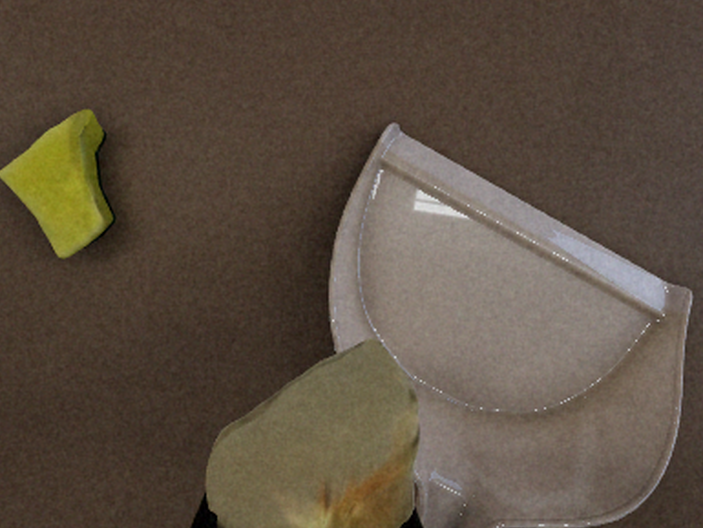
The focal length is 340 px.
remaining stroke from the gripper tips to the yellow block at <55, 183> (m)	0.093
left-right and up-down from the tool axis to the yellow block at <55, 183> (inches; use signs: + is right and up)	(-5.7, 4.4)
